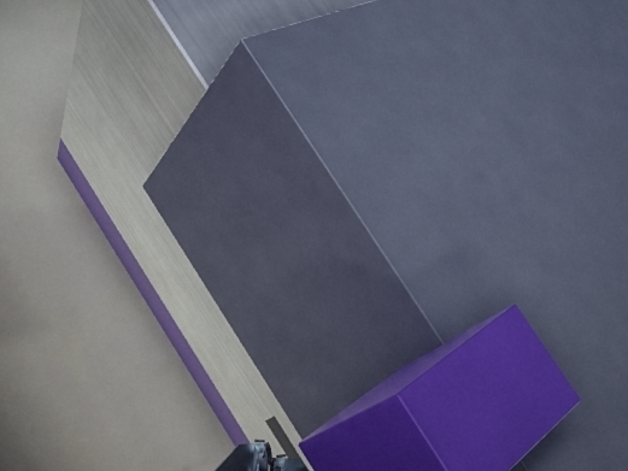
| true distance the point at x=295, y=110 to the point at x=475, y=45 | 37 mm |
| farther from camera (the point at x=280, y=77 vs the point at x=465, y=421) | The point at x=280, y=77 |
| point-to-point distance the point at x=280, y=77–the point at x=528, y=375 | 45 mm |
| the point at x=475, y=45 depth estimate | 123 mm |
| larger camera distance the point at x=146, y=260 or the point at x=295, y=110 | The point at x=146, y=260 |
